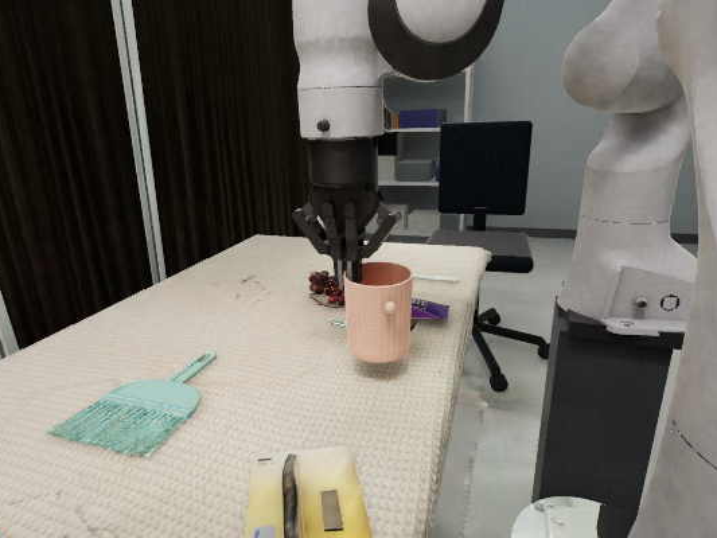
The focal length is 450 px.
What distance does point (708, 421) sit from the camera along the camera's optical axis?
0.617ft

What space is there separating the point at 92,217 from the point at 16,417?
0.540 metres

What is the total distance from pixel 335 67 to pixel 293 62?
3.748 ft

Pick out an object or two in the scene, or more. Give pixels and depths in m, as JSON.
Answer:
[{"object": "pink container", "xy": [366, 307], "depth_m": 0.494}, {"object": "toothpaste tube", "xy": [419, 307], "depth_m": 0.680}, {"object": "office chair", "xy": [484, 163], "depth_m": 2.162}, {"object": "teal hand broom", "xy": [155, 405], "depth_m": 0.488}]

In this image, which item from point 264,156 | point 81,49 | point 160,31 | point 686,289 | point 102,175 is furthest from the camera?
point 264,156

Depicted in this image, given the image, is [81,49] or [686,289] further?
[81,49]

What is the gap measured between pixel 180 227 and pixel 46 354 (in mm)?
631

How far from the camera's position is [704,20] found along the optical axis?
7.52 inches

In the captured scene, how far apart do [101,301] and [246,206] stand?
538mm

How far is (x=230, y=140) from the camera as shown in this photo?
1.283 metres

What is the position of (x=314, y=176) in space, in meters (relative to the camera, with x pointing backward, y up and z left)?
(-0.475, 0.097, 0.047)

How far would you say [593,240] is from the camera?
62.6 centimetres

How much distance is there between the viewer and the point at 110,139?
97.4 centimetres

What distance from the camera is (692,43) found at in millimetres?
199

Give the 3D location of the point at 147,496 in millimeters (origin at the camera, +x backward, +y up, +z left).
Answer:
(-377, -191, 177)

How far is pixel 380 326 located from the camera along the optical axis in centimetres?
49.9

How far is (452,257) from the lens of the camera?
3.263ft

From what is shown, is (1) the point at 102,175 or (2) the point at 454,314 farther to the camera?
(1) the point at 102,175
